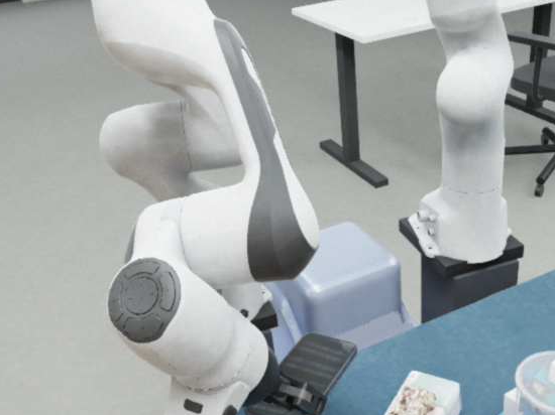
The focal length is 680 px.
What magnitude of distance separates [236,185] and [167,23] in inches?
6.47

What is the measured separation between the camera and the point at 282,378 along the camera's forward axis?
74.0 centimetres

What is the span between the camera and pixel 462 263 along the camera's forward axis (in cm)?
125.5

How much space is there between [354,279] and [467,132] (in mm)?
339

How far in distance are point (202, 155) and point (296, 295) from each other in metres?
0.39

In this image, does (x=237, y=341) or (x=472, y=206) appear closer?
(x=237, y=341)

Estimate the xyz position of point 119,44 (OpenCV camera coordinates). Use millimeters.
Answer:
(-149, -154, 673)

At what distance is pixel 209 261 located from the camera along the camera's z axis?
2.060ft

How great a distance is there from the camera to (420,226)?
4.530 feet

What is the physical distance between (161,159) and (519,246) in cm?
69.9

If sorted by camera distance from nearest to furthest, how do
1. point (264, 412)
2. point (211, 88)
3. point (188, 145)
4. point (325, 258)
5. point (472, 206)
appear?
point (211, 88) < point (264, 412) < point (188, 145) < point (472, 206) < point (325, 258)

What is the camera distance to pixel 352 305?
4.174 ft

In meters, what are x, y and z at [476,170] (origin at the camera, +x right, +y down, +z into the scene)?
(0.350, -0.065, 1.183)

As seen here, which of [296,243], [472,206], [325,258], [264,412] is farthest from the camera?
[325,258]

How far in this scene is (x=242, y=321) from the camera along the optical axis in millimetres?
663

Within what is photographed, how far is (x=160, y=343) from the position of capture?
566 mm

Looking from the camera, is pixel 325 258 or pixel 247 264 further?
pixel 325 258

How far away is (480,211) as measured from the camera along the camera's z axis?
4.004 feet

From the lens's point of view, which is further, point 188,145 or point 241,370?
point 188,145

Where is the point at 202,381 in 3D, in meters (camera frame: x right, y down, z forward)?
(-0.071, 0.164, 0.639)

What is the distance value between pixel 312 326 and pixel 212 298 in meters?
0.69

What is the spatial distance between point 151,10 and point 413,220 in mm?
873

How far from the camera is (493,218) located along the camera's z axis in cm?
123.7
